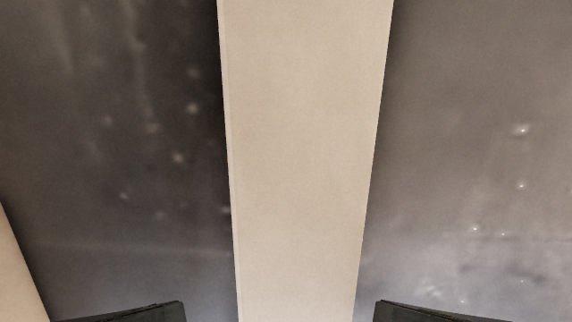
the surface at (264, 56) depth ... 0.066 m.
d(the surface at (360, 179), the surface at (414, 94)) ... 0.032 m.
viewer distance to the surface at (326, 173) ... 0.075 m.
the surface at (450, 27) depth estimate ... 0.080 m.
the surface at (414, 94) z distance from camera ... 0.087 m.
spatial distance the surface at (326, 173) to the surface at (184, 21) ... 0.057 m.
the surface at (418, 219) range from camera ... 0.102 m.
